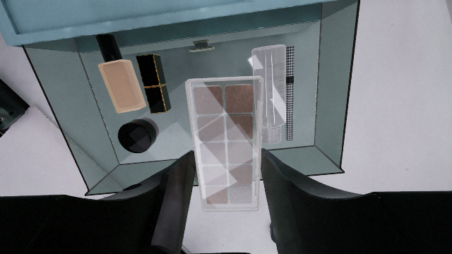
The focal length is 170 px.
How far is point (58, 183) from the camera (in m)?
0.400
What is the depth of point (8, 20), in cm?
15.3
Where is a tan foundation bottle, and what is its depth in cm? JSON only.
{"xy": [124, 92], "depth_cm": 22.4}
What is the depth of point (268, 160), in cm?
12.0
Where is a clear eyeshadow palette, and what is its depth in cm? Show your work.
Pixel: (227, 156)
Edge pixels: (192, 144), (261, 143)
Apparent size = sqrt((261 - 192)**2 + (144 - 143)**2) = 69 px
Physical size ~ 5.4 cm
Depth = focal length * physical size / apparent size = 170 * 5.4 / 69 = 13.3 cm
